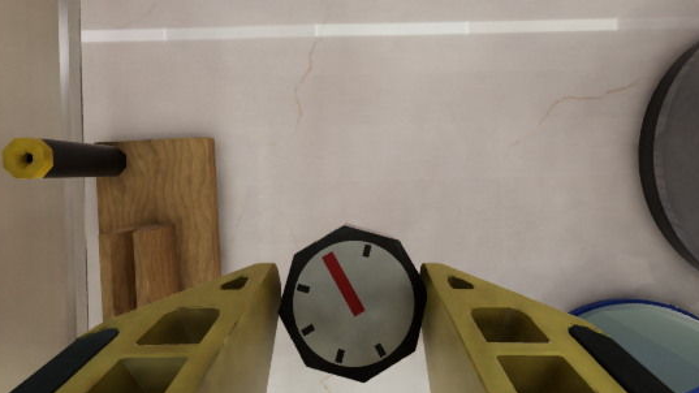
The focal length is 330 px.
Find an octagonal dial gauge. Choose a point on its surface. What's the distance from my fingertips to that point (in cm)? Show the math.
Where the fingertips would meet: at (354, 269), depth: about 8.9 cm
Octagonal dial gauge: at (374, 294), depth: about 7.9 cm
Forward = object depth - fingertip depth = 7.9 - 8.9 = -1.0 cm
Right of the fingertips: about 0.5 cm
Down from the fingertips: about 0.3 cm
Straight-line distance = sqrt(forward^2 + right^2 + down^2) = sqrt((-1.0)^2 + 0.5^2 + 0.3^2) = 1.2 cm
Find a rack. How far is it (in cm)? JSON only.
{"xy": [139, 210], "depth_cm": 26.4}
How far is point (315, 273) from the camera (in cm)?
8.0
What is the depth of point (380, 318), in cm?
7.8
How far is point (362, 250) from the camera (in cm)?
8.0
